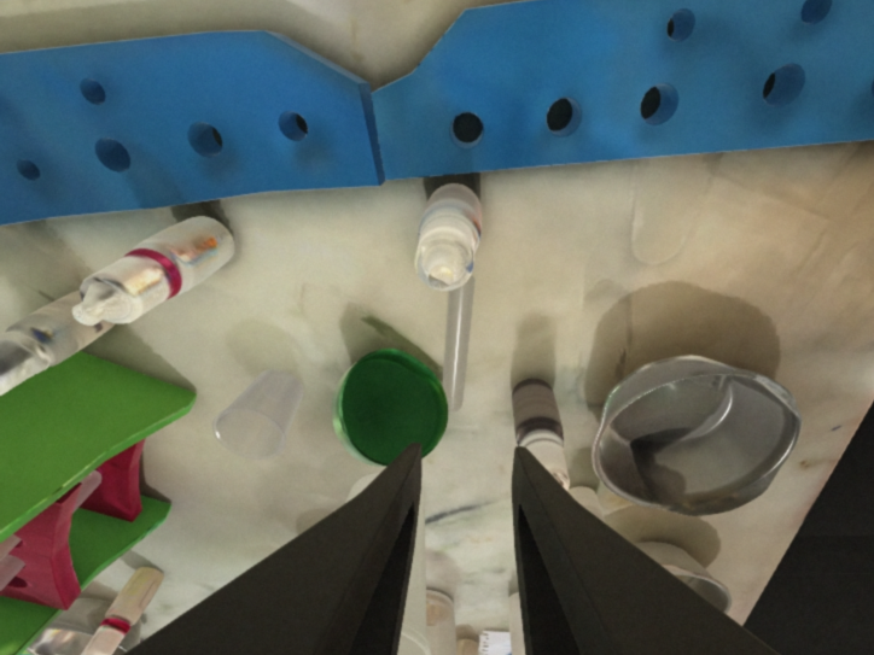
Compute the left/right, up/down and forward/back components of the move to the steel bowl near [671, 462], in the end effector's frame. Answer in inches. right 4.4in, down 3.1in, forward 3.6in
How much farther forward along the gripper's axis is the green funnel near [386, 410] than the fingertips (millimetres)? 89mm
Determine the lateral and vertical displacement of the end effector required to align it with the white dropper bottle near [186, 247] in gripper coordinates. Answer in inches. left 4.1in, up 1.9in
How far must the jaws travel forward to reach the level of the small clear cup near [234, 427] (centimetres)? 7.1cm
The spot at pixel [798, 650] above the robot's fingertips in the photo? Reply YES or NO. NO
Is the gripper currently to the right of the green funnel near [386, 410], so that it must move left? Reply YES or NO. YES
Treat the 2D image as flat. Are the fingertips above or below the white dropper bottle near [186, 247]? below
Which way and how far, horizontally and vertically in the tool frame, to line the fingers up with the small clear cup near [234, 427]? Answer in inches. left 4.5in, down 1.7in
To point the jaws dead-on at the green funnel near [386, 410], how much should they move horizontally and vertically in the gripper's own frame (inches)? left 1.7in, down 1.7in
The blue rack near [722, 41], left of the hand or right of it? right
